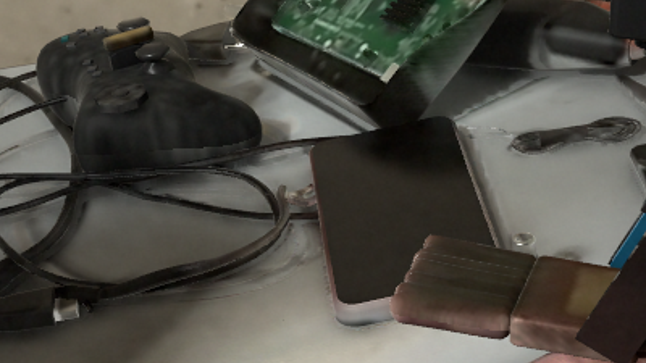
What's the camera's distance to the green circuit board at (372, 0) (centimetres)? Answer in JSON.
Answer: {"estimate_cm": 79.7}
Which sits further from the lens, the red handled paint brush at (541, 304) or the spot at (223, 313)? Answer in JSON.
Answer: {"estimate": "spot at (223, 313)"}
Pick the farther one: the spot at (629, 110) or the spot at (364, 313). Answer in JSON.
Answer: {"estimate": "spot at (629, 110)"}
